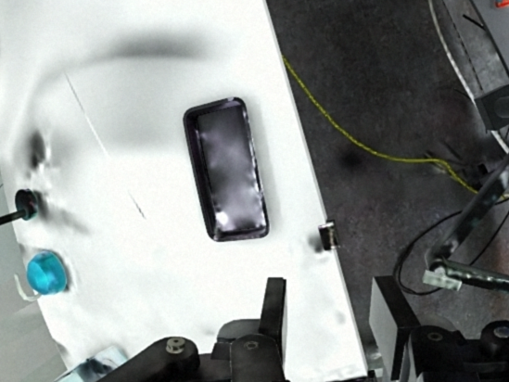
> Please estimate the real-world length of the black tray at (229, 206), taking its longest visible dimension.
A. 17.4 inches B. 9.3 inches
B
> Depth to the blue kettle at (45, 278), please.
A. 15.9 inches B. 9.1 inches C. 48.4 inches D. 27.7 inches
D
